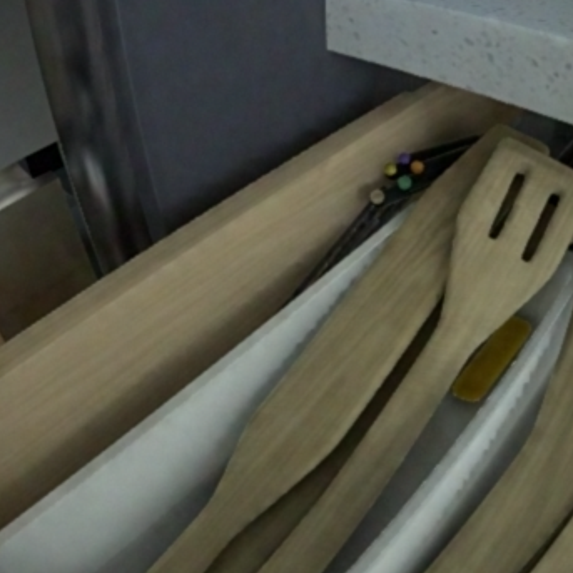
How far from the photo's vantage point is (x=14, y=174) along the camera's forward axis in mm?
237

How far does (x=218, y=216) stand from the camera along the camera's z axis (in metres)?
0.24

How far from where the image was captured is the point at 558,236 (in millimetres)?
245

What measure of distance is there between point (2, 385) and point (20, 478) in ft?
0.17

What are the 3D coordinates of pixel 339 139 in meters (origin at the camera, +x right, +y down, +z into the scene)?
(0.027, -0.074, 0.275)

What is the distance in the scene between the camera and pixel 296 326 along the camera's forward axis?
9.85 inches

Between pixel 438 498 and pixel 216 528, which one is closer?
pixel 438 498

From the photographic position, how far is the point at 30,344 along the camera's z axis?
193 millimetres

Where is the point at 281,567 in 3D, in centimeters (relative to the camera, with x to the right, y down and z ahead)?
(-0.6, 10.7, 19.6)

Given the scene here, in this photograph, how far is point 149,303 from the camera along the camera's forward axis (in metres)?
0.22

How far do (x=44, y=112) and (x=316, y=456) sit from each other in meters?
0.18

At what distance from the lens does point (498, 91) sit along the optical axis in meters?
0.22

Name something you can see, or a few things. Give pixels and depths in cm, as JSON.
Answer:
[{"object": "wide wooden turner", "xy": [426, 231], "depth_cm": 27.0}]

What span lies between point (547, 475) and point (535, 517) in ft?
0.06

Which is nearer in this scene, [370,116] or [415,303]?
[415,303]

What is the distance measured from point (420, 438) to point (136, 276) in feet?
0.47

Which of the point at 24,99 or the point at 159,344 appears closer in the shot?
the point at 24,99

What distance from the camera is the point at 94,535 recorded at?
20.6 cm
